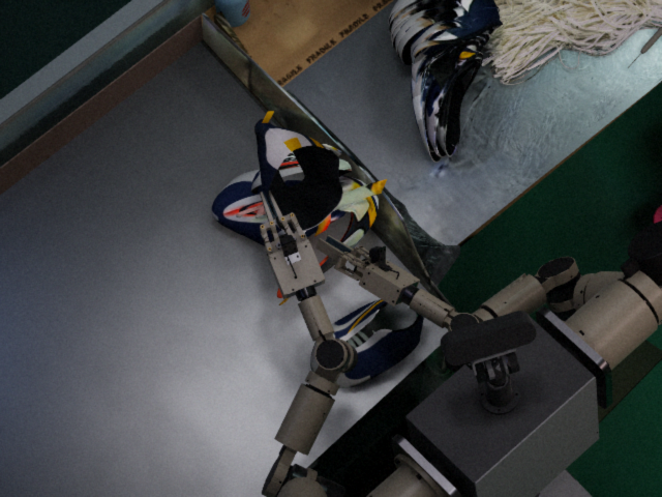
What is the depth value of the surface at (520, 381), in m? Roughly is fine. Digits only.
4.0
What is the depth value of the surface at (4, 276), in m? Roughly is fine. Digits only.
4.6
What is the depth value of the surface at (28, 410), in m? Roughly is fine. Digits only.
4.5
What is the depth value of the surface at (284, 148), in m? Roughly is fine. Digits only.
4.2
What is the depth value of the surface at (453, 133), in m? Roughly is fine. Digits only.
4.7
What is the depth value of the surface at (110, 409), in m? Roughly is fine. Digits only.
4.5
